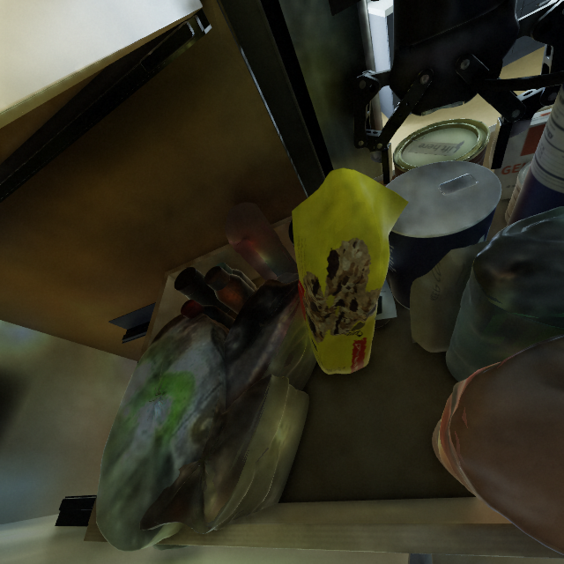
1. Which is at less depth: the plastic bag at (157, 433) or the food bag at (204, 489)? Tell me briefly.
Looks like the food bag.
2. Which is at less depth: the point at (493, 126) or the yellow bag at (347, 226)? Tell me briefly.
Looks like the yellow bag at (347, 226).
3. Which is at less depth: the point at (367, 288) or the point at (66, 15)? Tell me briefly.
Looks like the point at (66, 15).
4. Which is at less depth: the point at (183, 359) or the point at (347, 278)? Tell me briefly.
Looks like the point at (347, 278).
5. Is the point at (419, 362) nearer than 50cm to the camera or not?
yes
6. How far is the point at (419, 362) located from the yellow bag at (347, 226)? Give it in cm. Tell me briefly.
I'd say 18.9cm.
